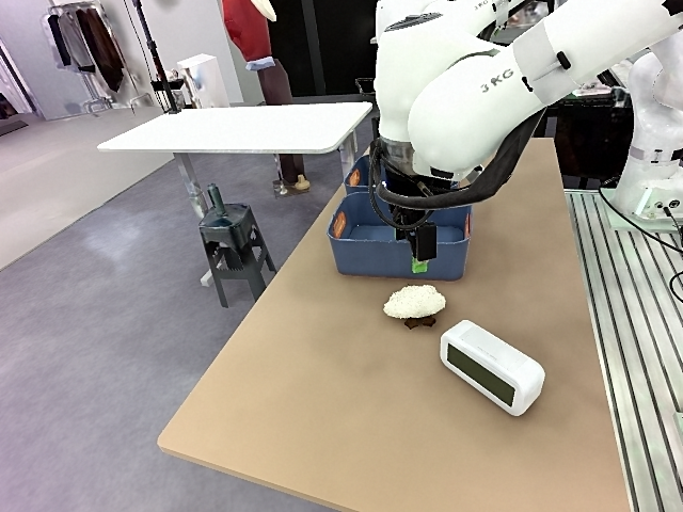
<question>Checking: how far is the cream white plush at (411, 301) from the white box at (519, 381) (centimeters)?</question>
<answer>22.6 centimeters.</answer>
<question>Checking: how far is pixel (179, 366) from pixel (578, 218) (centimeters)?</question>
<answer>174.6 centimeters.</answer>
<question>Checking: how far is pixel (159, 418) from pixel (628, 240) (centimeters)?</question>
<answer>178.5 centimeters.</answer>
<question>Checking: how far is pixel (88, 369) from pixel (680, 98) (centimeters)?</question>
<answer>243.1 centimeters.</answer>
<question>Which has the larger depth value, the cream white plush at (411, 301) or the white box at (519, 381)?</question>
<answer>The cream white plush.</answer>
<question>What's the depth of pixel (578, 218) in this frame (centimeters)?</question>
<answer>113.1 centimeters.</answer>
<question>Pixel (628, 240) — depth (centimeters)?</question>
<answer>101.9 centimeters.</answer>
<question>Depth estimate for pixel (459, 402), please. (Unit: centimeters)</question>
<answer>55.1 centimeters.</answer>
